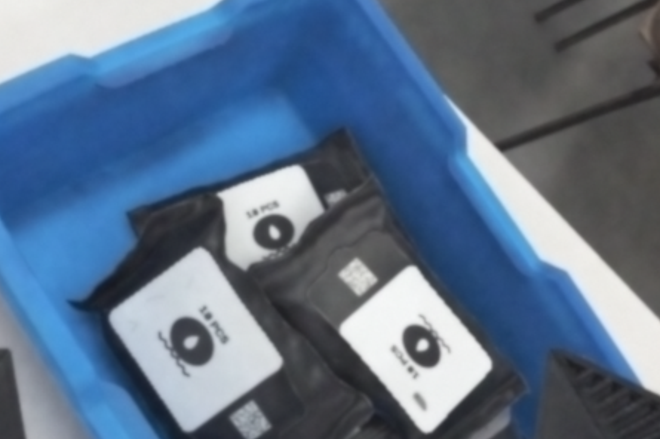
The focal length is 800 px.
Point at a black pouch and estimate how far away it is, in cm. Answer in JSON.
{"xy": [224, 338], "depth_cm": 35.1}
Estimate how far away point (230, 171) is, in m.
0.435
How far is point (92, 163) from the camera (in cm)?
39.2
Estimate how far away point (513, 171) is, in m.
0.531
